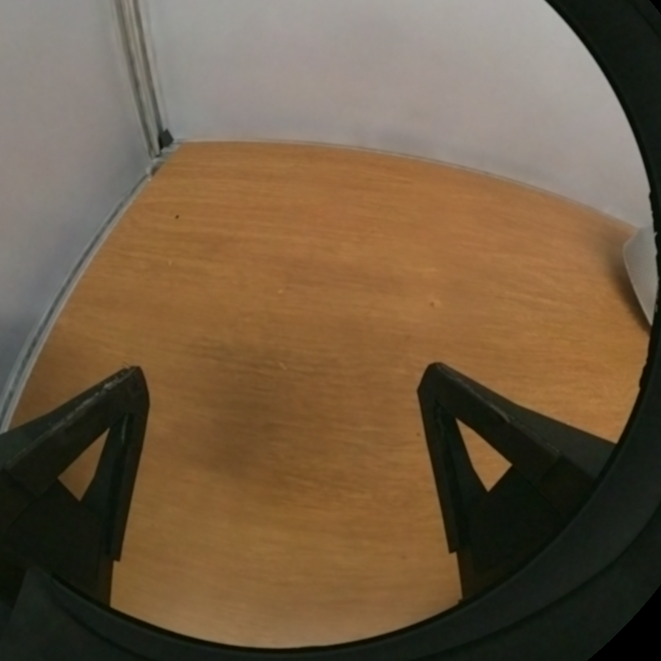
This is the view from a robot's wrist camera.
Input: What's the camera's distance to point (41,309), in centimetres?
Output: 24.7
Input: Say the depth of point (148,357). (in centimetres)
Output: 20.0
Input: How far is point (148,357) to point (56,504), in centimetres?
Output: 17.2
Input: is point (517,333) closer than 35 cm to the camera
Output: yep
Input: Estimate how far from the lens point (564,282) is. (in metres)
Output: 0.285
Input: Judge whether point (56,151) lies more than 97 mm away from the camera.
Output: yep
